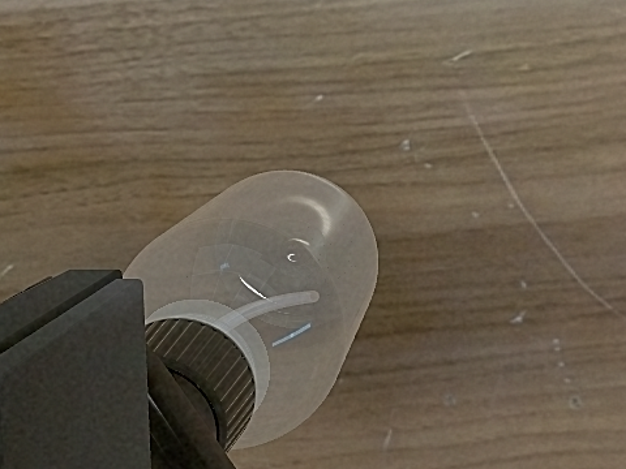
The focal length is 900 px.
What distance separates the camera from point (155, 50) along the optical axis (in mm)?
318

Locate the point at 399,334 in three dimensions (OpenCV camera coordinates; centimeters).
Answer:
(3.2, 3.6, 32.5)

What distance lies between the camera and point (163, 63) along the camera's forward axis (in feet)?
1.044

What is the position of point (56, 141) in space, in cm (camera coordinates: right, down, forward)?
(-8.9, -3.3, 33.2)

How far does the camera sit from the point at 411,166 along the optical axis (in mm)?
311

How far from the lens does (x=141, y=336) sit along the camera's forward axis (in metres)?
0.114

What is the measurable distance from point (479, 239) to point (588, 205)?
40 mm

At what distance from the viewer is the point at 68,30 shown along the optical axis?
1.056 ft

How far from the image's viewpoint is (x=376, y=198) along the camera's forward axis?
1.035 feet

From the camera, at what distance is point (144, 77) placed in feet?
1.052

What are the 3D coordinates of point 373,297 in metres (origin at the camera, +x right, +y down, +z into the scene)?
(0.022, 0.022, 0.324)

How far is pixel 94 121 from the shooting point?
32.8 cm

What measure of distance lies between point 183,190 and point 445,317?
0.339ft

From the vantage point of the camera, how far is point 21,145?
1.097ft
